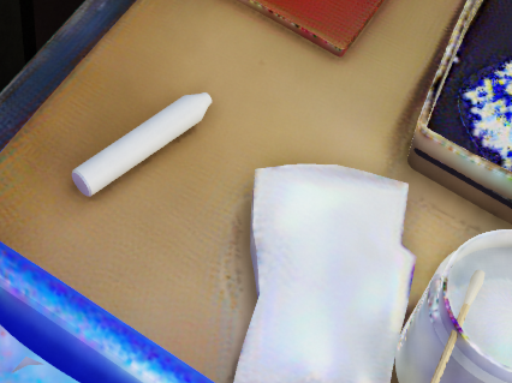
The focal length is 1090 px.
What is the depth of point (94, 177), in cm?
50.2
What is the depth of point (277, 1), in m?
0.571
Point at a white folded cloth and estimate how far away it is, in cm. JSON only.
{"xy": [307, 316], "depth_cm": 46.3}
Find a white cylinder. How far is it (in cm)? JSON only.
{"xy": [95, 168], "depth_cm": 50.3}
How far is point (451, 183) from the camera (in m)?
0.514
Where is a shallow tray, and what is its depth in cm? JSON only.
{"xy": [471, 174], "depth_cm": 49.8}
